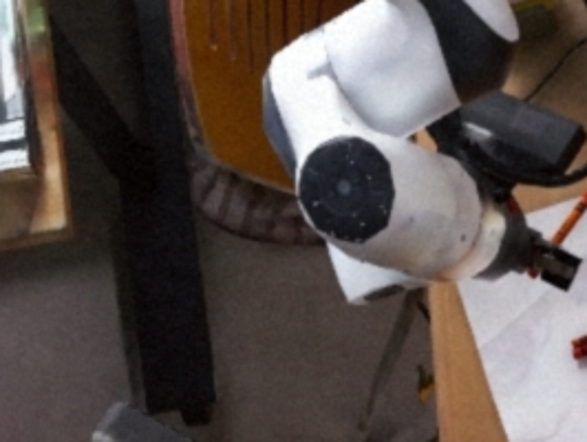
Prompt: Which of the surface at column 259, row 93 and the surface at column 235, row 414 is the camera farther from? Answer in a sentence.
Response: The more distant is the surface at column 235, row 414.

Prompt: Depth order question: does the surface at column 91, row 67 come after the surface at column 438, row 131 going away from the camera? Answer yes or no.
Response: yes

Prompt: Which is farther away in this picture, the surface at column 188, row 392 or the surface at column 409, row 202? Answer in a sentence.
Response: I think the surface at column 188, row 392.

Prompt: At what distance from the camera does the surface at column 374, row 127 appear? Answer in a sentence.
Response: I'd say 2.18 m.

